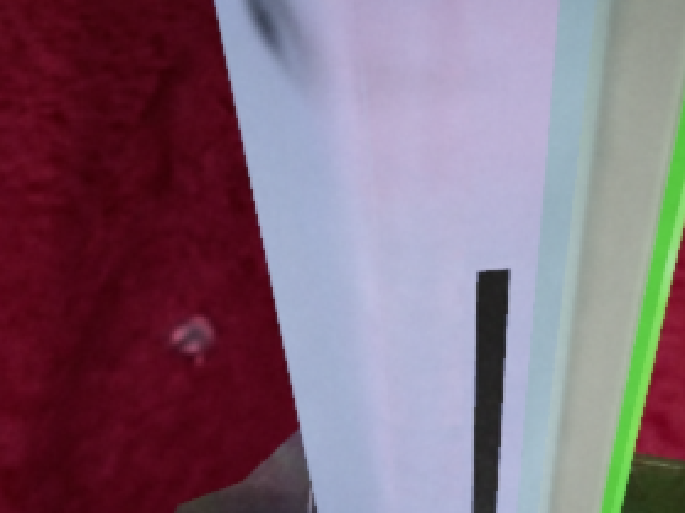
[request] Depth ordering question: the surface at (114,101) in front of the surface at (340,501) relative to the camera? Yes or no?
[reply] no
[request] Depth ordering question: the surface at (57,482) in front of the surface at (305,308) relative to the camera? Yes or no?
[reply] no
[request] Depth ordering question: the surface at (133,258) in front of the surface at (445,349) relative to the camera? Yes or no?
[reply] no
[request] depth from camera for the surface at (241,234)
In centimeters, please.
[reply] 31.2
[request] how far is the surface at (340,501) from the surface at (133,258) in real life
In centimeters, please.
[reply] 23.4
